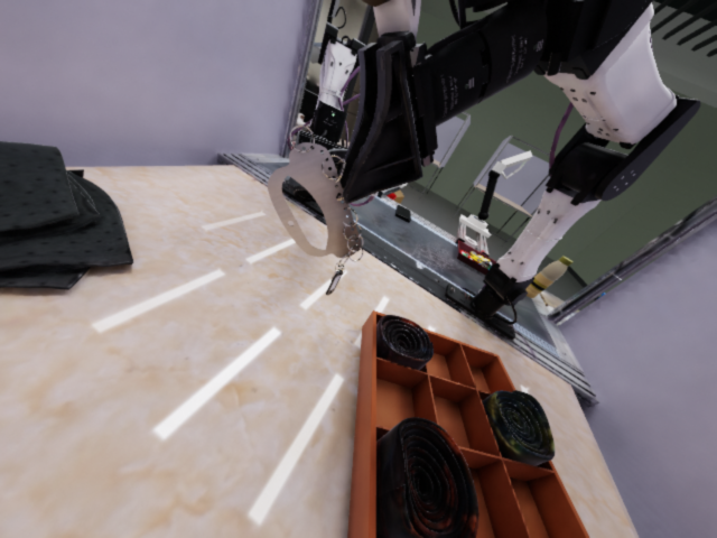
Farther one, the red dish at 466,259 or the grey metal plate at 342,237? the red dish
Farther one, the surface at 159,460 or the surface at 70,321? the surface at 70,321
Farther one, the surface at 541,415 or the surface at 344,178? the surface at 541,415
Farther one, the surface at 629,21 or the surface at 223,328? the surface at 223,328
